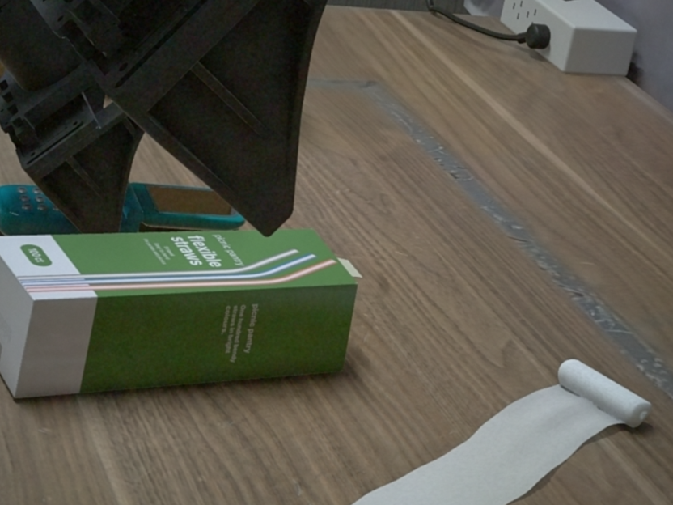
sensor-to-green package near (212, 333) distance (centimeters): 93.2
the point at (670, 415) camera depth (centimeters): 100.9
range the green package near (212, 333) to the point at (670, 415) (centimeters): 27.2
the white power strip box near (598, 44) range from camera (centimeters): 158.0
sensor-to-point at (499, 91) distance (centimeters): 150.4
